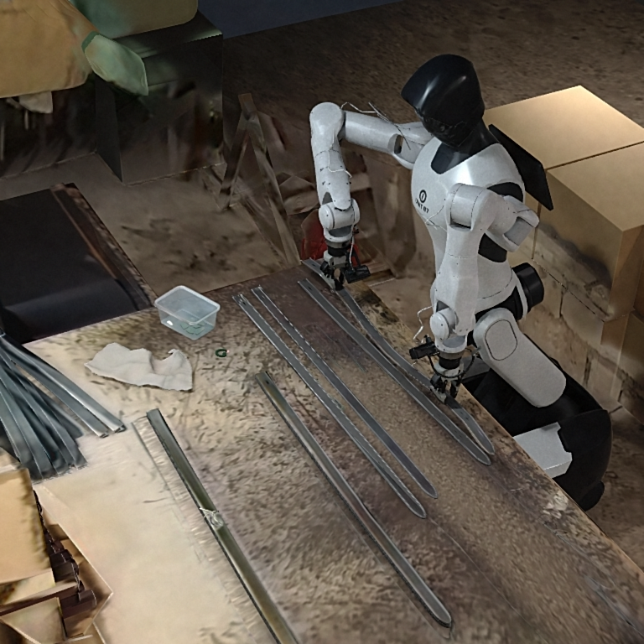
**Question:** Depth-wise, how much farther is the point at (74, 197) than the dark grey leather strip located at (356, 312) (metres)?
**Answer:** around 0.66 metres

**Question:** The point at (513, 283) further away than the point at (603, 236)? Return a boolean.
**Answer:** false

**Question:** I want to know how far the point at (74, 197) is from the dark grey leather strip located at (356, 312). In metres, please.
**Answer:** around 1.20 metres

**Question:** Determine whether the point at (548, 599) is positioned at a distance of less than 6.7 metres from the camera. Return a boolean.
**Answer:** true

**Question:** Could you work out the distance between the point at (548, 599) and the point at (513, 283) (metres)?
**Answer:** around 1.11 metres

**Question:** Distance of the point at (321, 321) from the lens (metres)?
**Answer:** around 4.41 metres

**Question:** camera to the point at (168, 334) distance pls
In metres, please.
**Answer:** around 4.35 metres

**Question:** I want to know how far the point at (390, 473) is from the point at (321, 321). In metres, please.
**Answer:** around 0.69 metres

